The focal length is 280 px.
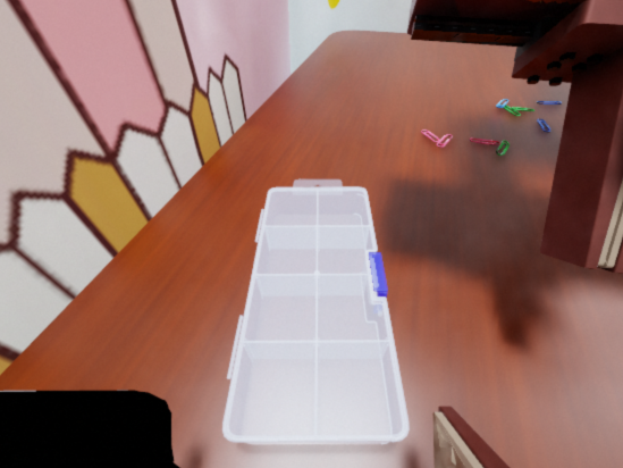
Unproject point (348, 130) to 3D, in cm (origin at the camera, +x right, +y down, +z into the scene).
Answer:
(4.0, -10.7, 28.7)

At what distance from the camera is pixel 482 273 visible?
16.6 centimetres

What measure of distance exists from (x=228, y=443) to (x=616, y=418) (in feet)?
0.531

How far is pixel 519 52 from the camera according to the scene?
0.104m

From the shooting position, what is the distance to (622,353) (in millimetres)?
132

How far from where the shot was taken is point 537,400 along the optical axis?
12.1 cm

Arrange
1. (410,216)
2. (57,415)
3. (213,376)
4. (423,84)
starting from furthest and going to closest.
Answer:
(423,84), (410,216), (213,376), (57,415)

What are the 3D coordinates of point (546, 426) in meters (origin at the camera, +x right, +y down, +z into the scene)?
(0.098, 0.080, 0.115)

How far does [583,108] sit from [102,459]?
0.140 metres

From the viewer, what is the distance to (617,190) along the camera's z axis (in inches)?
3.25

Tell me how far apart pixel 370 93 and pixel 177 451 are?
1.220 ft

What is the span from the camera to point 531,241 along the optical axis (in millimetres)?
181

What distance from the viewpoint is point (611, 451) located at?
10.8 cm

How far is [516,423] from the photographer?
116mm

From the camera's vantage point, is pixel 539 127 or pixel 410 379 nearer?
pixel 410 379

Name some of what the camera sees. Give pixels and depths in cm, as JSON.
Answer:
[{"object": "clear plastic sorting box", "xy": [310, 383], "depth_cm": 10.7}]

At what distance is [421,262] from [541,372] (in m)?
0.075

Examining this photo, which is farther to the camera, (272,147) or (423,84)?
(423,84)
